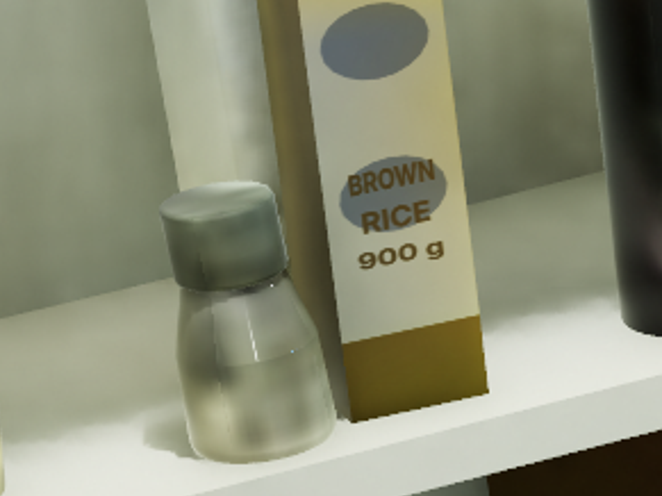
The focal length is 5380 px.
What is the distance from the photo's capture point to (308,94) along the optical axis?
5.548ft

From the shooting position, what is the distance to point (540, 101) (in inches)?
76.82

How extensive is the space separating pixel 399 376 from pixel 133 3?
238 millimetres

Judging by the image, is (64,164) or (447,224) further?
(64,164)

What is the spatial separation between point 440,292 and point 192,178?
0.15 metres

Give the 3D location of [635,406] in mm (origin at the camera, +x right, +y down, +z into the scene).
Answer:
(97, 50, 1716)

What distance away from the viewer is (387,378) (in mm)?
1718

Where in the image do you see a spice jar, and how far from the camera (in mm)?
(230, 326), 1687 mm

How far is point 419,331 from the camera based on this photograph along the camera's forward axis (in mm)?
1716

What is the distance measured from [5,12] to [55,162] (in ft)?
0.19

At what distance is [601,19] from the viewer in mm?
1737

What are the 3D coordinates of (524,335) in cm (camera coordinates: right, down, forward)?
(6.4, 2.9, 178.3)

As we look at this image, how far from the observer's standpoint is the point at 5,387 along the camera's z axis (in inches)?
71.78

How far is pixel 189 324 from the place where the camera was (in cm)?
169.6

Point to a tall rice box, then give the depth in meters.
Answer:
(378, 89), 1.693 meters

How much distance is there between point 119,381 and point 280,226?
0.08 m

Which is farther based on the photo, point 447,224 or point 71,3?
point 71,3

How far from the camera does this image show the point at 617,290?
1783 millimetres
